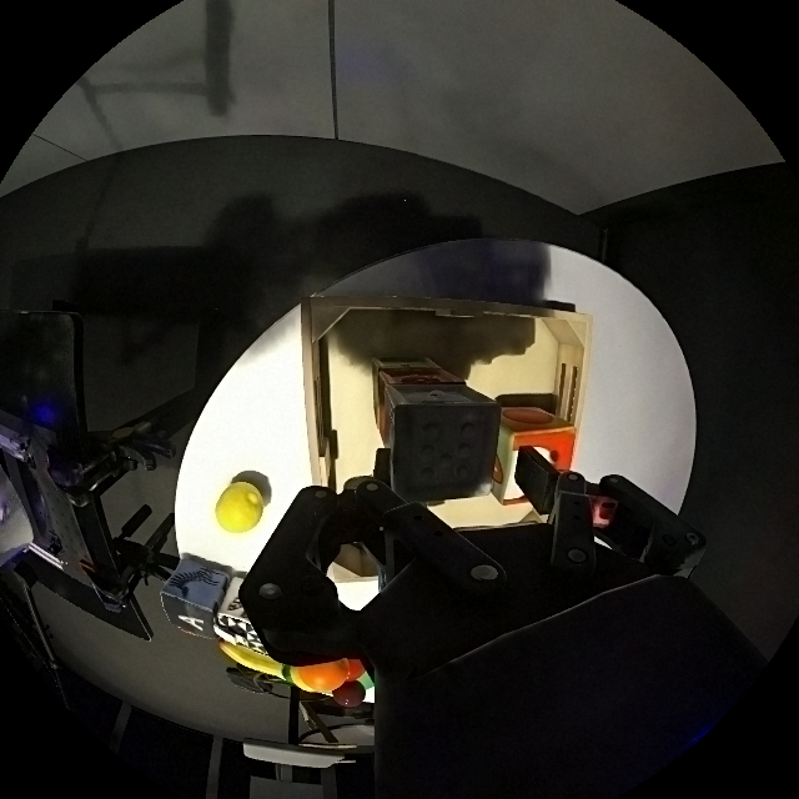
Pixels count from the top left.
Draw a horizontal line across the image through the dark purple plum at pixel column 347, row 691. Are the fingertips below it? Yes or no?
no
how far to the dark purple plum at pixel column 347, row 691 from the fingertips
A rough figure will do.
44 centimetres
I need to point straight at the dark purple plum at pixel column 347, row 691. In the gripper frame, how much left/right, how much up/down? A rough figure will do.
left by 10 centimetres and down by 42 centimetres
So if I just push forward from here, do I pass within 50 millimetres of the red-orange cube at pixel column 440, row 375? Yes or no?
yes
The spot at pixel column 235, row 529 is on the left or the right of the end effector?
left
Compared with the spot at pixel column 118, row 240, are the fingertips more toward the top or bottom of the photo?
bottom
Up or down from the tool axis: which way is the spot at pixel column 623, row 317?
up
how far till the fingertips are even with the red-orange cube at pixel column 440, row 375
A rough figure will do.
9 centimetres
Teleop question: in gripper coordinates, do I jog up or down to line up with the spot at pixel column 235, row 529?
down
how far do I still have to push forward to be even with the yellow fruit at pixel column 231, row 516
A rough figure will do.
9 centimetres
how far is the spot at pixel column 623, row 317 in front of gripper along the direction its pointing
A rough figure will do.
19 centimetres
